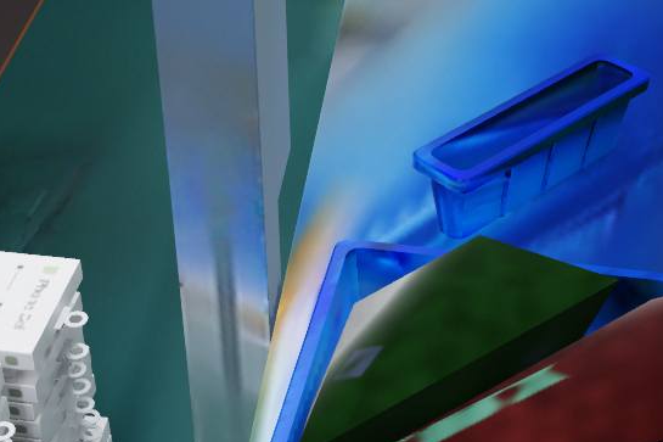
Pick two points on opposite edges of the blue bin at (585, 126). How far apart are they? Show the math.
Physical size ≈ 5.1 cm
Opposite edges: (514, 97), (560, 181)
Size in the image = sqrt((560 - 514)^2 + (181 - 97)^2) = 96 px
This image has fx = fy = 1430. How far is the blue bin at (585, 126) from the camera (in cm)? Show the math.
Distance = focal length * physical size / size in the image = 1430 * 5.1 / 96 = 76.0 cm
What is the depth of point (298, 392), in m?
0.523
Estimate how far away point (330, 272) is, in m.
0.578
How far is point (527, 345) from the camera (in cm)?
53.0
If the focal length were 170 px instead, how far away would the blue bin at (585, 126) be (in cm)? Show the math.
Distance = focal length * physical size / size in the image = 170 * 5.1 / 96 = 9.0 cm
